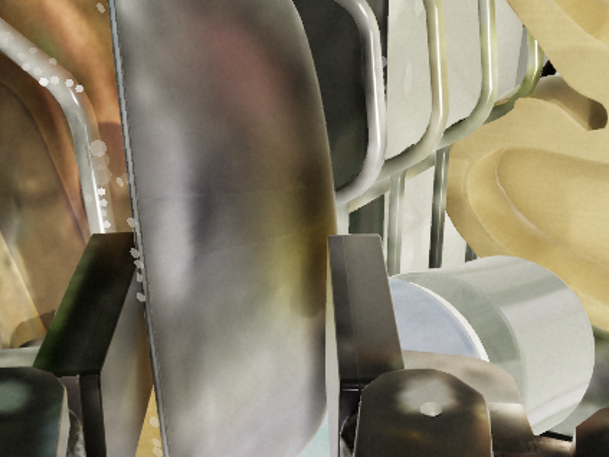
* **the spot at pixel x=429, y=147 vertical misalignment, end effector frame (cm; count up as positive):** -2.7
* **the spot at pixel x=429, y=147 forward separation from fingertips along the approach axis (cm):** 14.4
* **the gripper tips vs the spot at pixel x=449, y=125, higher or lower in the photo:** lower
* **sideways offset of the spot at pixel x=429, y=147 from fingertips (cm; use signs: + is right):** +4.5
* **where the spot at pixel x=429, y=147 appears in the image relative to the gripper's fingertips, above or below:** above
